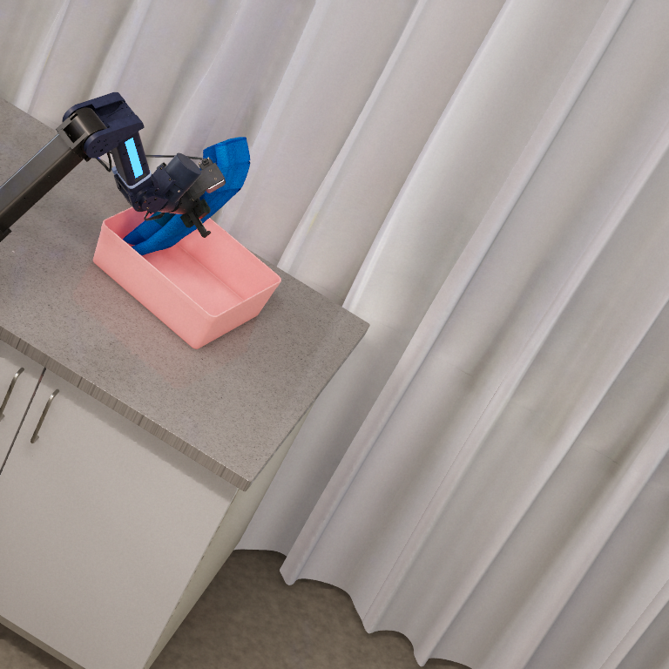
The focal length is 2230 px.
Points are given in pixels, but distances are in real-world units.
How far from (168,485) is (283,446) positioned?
0.451 meters

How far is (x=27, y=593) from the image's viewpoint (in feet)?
15.025

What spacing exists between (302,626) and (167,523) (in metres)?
0.851

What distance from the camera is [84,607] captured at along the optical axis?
4539 mm

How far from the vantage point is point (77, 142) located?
12.866ft

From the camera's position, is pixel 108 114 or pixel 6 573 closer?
pixel 108 114

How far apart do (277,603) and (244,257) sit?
97.8cm

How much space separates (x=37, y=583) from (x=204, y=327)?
0.666 metres

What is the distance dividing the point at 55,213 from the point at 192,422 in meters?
0.590

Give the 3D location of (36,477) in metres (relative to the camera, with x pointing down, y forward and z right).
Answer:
(0.284, 4.412, -0.591)

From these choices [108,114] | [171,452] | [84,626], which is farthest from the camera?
[84,626]

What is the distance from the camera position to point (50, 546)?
14.729ft

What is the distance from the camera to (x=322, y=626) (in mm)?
5122

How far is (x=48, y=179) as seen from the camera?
394.7 centimetres

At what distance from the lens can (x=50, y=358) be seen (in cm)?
420.7

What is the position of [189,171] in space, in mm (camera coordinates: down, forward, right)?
(-307, 4191, -273)

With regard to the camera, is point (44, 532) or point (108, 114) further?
point (44, 532)

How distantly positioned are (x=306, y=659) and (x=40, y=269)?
1193 mm

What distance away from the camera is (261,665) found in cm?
495.9

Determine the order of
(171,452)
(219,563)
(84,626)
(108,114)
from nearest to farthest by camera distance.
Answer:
(108,114), (171,452), (84,626), (219,563)

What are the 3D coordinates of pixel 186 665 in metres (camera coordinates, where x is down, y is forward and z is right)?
(0.723, 4.874, -0.323)

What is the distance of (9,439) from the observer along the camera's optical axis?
438.9cm

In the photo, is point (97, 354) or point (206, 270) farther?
point (206, 270)
